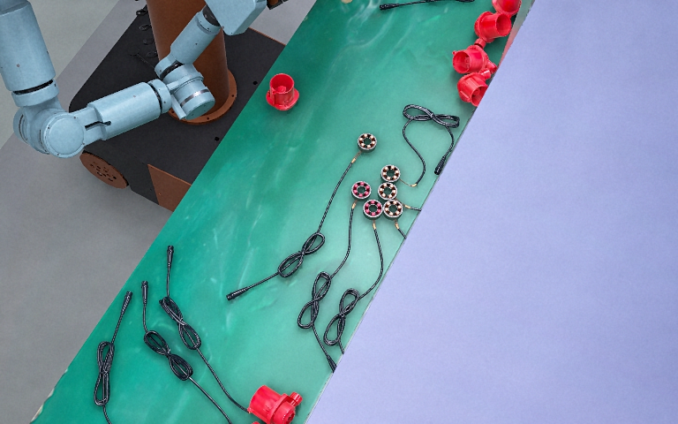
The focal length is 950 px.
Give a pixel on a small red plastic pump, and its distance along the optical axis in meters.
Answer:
(272,412), 1.508 meters

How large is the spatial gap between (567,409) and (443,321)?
0.17 metres

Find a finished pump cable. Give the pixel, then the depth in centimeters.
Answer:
(182, 323), 160.9 centimeters

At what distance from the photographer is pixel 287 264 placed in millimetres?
1671

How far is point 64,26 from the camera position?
109.91 inches

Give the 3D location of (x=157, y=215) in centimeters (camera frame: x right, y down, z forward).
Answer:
(-48.5, 1.1, 253.7)

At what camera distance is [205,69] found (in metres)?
2.17

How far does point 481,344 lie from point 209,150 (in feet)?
4.42

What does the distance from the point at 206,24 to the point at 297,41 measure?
356mm

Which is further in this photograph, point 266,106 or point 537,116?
point 266,106

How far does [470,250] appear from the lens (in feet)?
3.73

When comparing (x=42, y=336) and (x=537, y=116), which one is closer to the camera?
(x=537, y=116)

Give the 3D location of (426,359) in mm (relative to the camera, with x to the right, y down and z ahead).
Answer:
(99, 167, 1075)

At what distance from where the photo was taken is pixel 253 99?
1828 millimetres

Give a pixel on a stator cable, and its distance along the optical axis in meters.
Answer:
(322, 274), 1.665 meters

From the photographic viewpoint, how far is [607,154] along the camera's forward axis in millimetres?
1204

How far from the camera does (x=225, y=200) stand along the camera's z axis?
5.674 feet

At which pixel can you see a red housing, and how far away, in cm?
(466,59), 184.2 cm

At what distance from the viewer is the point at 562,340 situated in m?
1.09

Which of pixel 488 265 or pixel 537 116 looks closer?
pixel 488 265

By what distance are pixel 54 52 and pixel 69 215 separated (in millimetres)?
532
